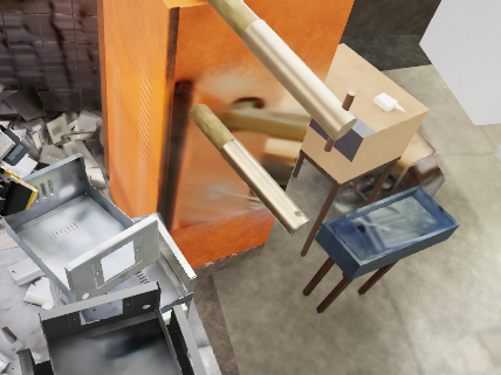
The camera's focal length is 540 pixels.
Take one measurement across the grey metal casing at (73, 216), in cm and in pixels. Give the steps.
True span ≈ 23.1 cm
Edges: (32, 173), (129, 276)
Apparent span = sqrt((129 - 32)^2 + (276 - 173)^2) = 141 px
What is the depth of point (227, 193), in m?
1.699
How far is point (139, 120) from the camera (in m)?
1.467
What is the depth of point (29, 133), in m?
2.220
